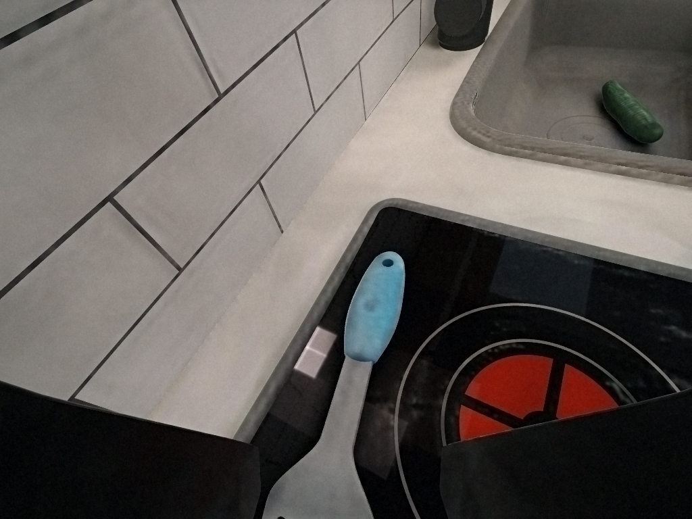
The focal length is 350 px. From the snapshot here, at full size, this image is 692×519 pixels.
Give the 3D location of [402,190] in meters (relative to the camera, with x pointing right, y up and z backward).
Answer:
(0.030, 0.036, -0.183)

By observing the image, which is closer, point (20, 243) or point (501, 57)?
point (20, 243)

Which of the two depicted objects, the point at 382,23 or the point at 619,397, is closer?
the point at 619,397

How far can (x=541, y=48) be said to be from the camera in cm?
33.5

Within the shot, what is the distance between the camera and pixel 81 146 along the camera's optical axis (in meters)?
0.09

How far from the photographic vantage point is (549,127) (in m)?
0.29

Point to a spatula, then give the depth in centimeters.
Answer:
(375, 318), 12.5 centimeters

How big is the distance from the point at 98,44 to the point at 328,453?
121 millimetres

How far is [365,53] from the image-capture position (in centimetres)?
19.7

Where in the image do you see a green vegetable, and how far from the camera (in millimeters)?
[634,120], 261 millimeters

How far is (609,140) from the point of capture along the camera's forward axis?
27.3 centimetres

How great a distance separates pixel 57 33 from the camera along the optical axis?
0.249 ft

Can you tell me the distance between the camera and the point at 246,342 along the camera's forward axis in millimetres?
145

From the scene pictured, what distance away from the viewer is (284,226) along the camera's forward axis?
17.7 centimetres

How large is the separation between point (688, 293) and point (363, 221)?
0.13 metres

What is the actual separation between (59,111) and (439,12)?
24.5cm

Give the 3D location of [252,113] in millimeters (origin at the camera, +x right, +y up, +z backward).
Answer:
(-36, 56, -134)

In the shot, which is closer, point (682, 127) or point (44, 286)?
point (44, 286)

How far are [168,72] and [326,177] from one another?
10.5 centimetres
